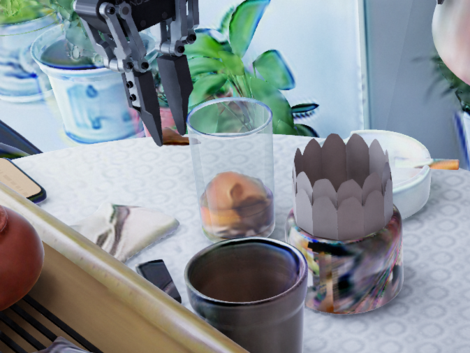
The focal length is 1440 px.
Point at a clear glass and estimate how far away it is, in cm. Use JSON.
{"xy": [245, 133], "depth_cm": 93.5}
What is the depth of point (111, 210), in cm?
102.2
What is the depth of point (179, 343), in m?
0.788
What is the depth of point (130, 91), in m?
1.032
